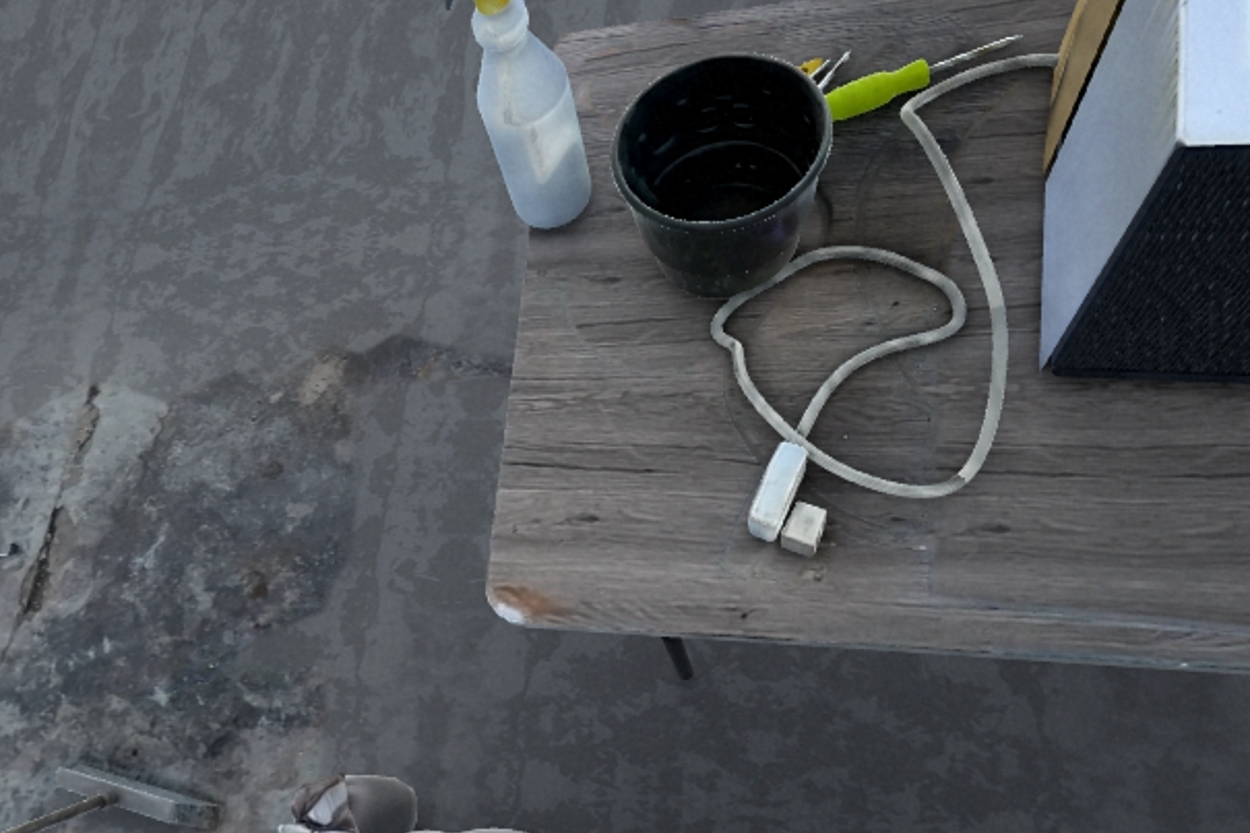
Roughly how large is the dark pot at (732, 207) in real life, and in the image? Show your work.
Real size ~ 18.1 cm
Edges: (683, 64), (782, 268)
Size in pixels = sqrt((782 - 683)**2 + (268 - 64)**2) = 227 px
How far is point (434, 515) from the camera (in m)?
1.554
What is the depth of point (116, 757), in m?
1.548
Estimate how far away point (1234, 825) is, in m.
1.114
